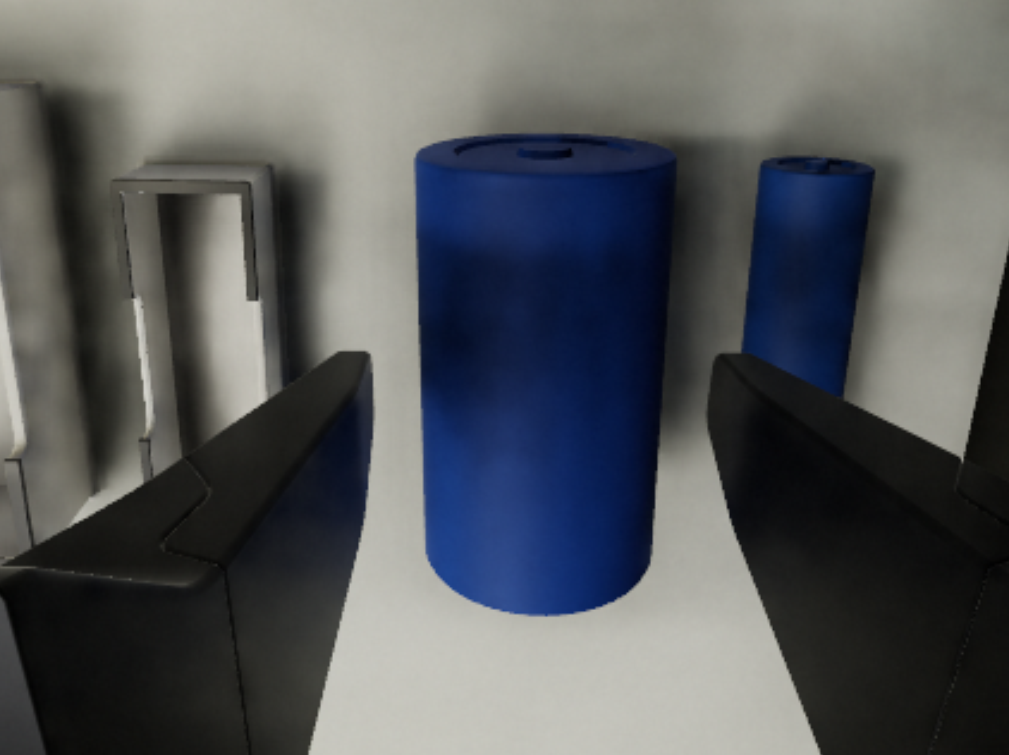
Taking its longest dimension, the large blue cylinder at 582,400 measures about 0.061 meters.
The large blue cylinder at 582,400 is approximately 0.031 meters in width.
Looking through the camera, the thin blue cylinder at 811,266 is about 0.118 meters away.
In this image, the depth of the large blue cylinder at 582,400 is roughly 0.104 meters.
